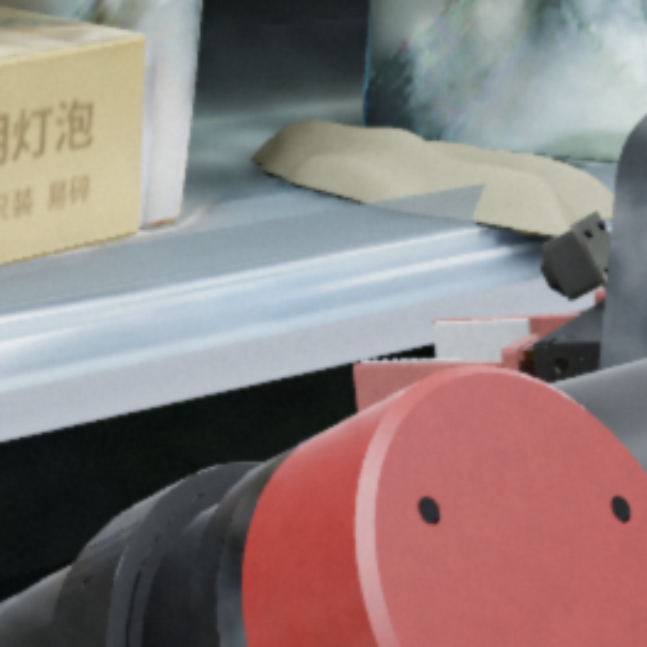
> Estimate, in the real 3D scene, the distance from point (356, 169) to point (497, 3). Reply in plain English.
Straight line: 0.16 meters.
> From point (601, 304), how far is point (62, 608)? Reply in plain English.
Somewhere around 0.64 meters.
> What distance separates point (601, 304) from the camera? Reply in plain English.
Around 1.10 meters.
